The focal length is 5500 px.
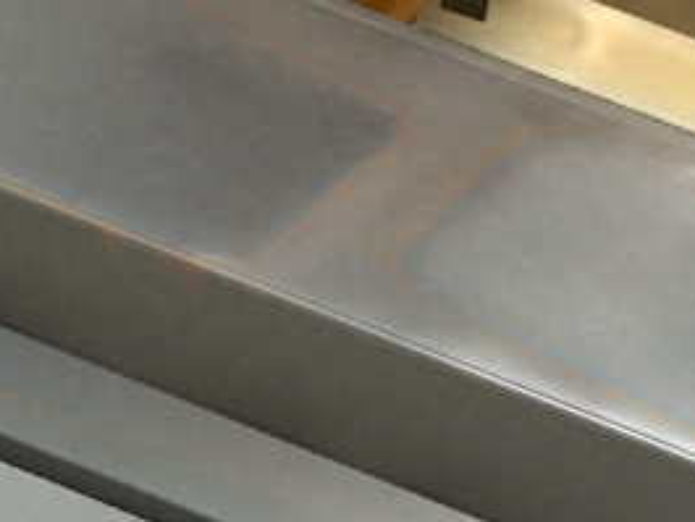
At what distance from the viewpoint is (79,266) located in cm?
124.4

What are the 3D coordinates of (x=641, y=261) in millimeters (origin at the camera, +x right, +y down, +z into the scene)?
(67, 0, 1260)

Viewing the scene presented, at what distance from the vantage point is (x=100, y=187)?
4.090 feet

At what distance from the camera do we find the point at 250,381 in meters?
1.24

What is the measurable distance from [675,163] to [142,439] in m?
0.15

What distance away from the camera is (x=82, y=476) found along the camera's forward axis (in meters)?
1.23

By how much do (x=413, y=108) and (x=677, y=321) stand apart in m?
0.09

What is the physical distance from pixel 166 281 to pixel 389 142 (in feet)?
0.24

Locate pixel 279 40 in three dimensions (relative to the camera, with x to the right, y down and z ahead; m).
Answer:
(-0.016, -0.052, 1.306)

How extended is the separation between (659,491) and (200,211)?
0.12m

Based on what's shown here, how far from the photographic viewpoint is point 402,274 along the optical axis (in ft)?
4.07

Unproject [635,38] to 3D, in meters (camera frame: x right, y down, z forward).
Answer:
(0.074, -0.057, 1.400)

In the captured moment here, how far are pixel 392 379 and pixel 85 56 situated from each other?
12.0 cm

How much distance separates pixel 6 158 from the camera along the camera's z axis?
1.25 m

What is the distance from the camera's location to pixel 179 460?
123.4cm

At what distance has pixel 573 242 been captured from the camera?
1.26 meters

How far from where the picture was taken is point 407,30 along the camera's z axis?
1.32 m
